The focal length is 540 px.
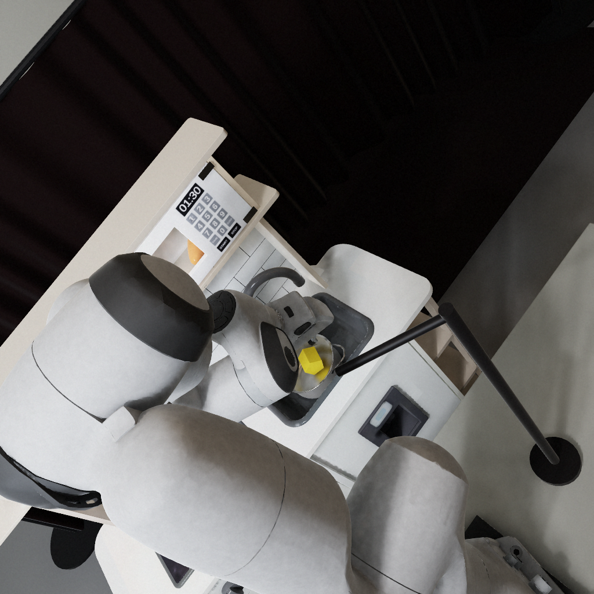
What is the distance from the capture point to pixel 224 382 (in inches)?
30.41

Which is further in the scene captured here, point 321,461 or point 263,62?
point 263,62

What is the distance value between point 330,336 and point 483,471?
0.381 metres

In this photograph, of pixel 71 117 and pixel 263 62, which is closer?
pixel 71 117

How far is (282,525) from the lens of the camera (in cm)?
38.8

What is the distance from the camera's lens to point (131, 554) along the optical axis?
101.1 cm

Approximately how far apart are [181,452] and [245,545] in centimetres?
8.3

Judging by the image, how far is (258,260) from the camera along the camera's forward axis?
103.7 cm

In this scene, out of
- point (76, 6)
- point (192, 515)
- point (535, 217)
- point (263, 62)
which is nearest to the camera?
point (192, 515)

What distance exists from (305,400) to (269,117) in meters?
1.130

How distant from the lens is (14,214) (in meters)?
1.453

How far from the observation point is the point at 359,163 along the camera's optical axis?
2066 millimetres

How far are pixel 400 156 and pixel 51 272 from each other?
1.239m

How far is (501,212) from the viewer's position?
5.276ft

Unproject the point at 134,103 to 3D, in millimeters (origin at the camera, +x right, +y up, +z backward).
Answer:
(-456, 542, -1512)

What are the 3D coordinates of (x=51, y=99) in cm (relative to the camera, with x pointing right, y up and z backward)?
(-62.7, 50.5, -138.1)

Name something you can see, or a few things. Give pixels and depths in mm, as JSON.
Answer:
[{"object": "yellow block", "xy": [307, 362], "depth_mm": 1038}, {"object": "microwave door", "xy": [196, 228], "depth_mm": 821}, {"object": "tap spout", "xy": [253, 282], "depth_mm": 989}]

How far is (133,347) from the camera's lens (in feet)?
1.243
